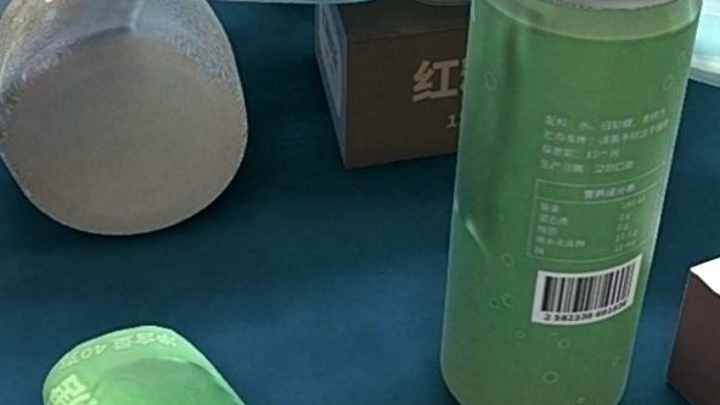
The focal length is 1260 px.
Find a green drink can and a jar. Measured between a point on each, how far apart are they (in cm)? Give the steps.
Green drink can: pixel (526, 290), depth ≈ 33.2 cm
Jar: pixel (96, 101), depth ≈ 39.5 cm
Gap in the image plane ≈ 14.1 cm
Depth gap = 39.5 − 33.2 = 6.3 cm
Total distance = √(gap in the image plane² + depth gap²) = √(14.1² + 6.3²) = 15.4 cm
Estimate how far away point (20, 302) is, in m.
0.403
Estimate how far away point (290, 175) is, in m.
0.468
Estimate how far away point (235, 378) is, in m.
0.382
